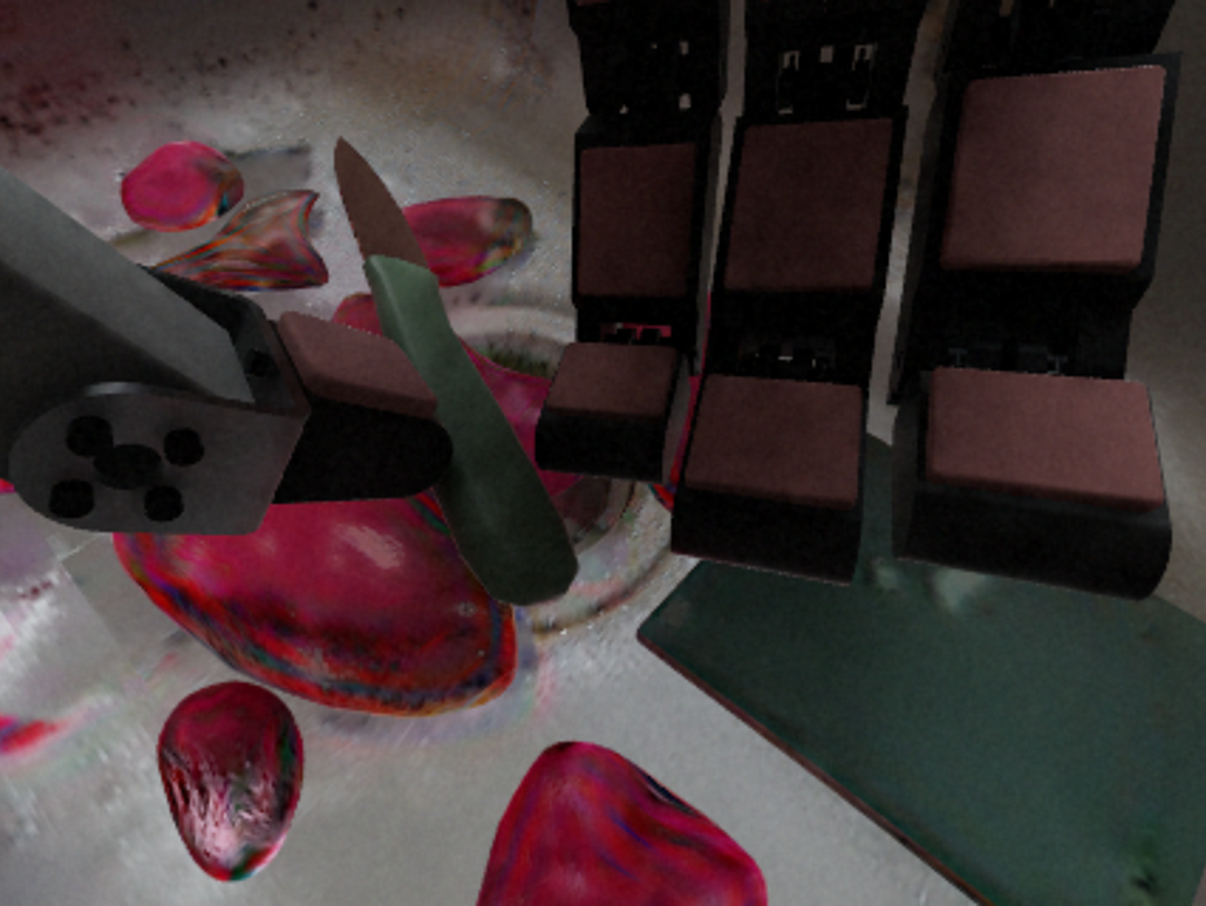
1. what length is the dragon fruit peel seen at column 230, row 734
Measure in mm. Leave out the unit.
36
